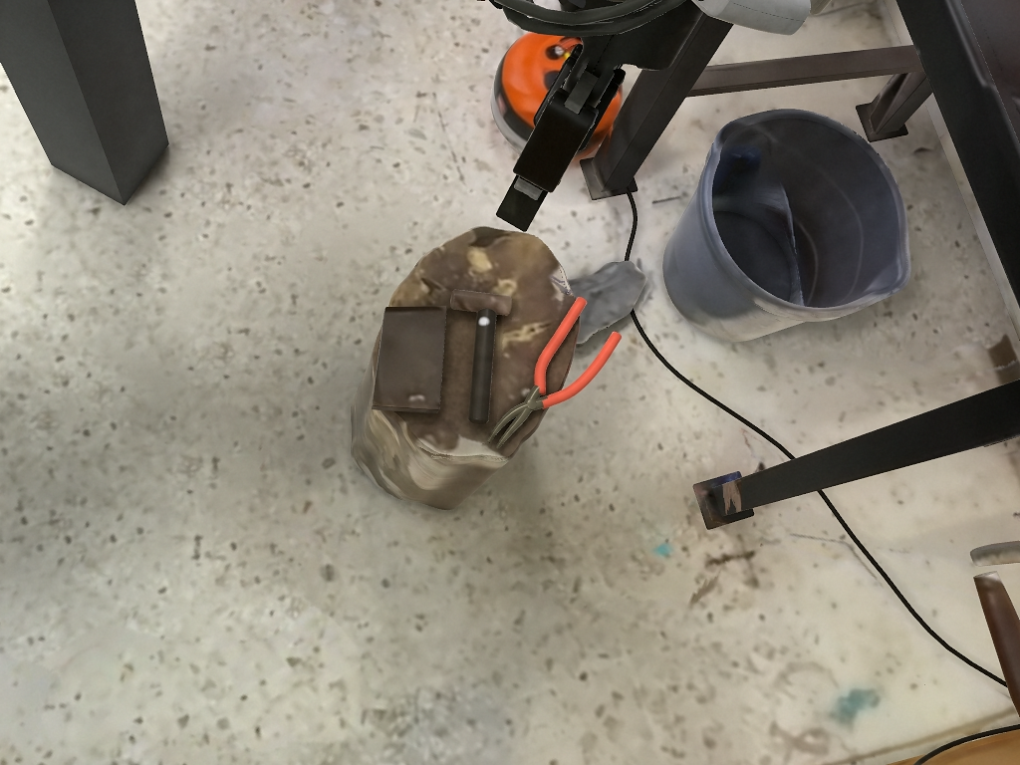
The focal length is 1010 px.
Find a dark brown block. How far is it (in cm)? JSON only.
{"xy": [399, 390], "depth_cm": 100.7}
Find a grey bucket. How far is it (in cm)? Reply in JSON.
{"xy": [747, 255], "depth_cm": 159.9}
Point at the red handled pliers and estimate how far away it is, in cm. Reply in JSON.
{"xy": [520, 414], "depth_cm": 103.8}
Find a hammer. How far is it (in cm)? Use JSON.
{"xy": [482, 406], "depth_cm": 102.0}
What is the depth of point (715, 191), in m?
1.535
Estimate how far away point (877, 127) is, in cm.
169.6
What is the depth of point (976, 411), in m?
0.871
